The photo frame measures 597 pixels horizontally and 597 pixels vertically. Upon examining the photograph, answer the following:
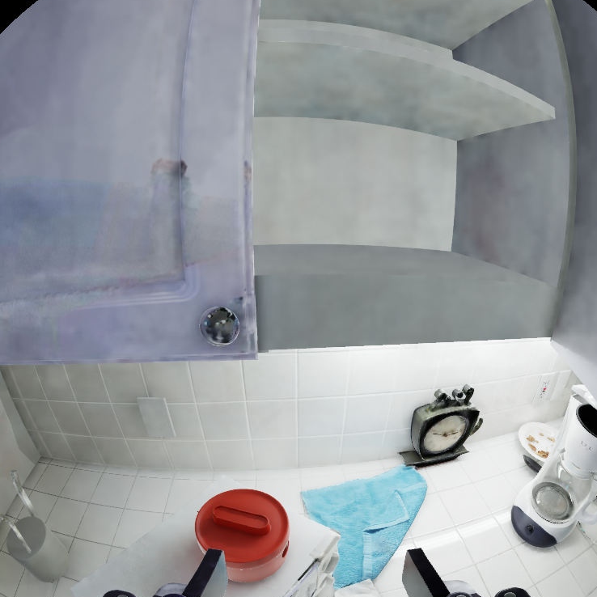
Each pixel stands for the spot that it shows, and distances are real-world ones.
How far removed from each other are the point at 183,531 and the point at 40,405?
1.947ft

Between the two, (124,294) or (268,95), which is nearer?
(124,294)

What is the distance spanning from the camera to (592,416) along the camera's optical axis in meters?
0.391

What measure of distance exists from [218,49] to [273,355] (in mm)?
519

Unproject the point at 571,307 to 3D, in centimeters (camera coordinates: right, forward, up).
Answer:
(31.9, 25.4, 0.4)

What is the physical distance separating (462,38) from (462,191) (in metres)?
0.328

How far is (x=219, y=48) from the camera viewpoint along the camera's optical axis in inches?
7.17

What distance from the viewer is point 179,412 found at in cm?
61.1

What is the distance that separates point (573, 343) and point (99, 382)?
848 millimetres

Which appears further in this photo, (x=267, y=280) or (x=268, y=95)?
(x=268, y=95)

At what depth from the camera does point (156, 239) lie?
0.222 metres

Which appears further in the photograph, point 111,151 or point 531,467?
point 531,467

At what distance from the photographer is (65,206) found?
0.202 metres

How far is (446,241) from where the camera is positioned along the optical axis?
0.543 meters

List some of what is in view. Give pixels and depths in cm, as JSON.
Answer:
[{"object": "round red container", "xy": [236, 513], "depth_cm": 29.8}, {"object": "white plate", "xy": [536, 427], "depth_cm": 71.7}, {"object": "clear glass carafe", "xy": [561, 505], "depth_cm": 34.6}]

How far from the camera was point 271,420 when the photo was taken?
63.6 centimetres

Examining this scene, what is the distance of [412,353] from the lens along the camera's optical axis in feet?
2.036

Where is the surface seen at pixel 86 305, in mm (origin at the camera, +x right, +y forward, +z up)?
(-191, 228, 1)
